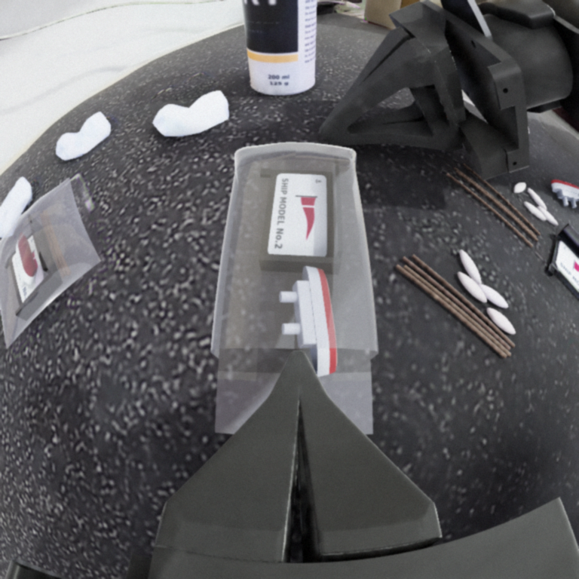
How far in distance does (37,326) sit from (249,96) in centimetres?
21.7

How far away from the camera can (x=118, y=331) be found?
121mm

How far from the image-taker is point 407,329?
120 millimetres

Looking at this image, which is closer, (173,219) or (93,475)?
(93,475)

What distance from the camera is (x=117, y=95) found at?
21.8 centimetres

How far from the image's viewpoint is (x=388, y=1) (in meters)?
0.25

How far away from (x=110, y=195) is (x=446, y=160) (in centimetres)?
22.1

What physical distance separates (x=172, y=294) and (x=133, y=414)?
0.06 meters

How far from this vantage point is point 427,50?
0.09 meters

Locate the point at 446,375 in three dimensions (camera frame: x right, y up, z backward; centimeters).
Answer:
(6.8, -3.7, -11.1)

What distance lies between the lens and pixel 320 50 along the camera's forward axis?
0.778 feet

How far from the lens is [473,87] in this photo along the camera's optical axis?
0.377 feet

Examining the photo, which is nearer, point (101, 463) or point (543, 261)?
point (101, 463)

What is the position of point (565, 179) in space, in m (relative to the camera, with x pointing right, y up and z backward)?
(0.247, 0.099, -0.166)

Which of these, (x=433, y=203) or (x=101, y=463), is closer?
(x=101, y=463)

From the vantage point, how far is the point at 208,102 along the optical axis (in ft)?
0.57

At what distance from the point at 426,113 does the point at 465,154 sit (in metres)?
0.07
